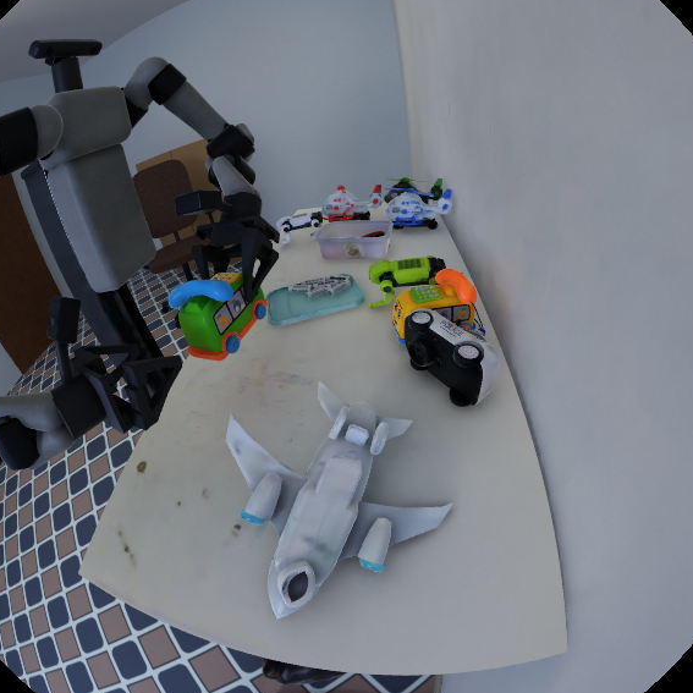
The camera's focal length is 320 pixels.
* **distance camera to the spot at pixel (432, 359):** 386 mm
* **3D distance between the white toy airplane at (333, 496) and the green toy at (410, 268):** 374 mm
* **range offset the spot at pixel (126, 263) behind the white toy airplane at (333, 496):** 284 mm
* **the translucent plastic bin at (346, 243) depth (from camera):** 692 mm
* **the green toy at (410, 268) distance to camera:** 499 mm
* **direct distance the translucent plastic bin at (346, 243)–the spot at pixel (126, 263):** 477 mm
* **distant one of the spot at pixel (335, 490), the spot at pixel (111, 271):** The spot at pixel (111, 271)
